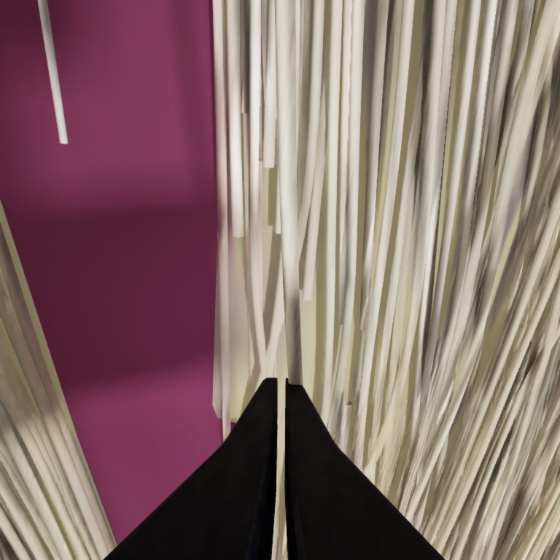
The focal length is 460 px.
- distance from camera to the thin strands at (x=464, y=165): 5.7 in
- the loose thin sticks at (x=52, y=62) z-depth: 4.5 in
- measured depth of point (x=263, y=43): 4.9 in
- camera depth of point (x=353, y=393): 7.5 in
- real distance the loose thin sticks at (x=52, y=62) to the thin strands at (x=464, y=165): 4.7 in
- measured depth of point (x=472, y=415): 7.5 in
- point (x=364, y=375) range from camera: 6.9 in
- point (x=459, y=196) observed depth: 5.9 in
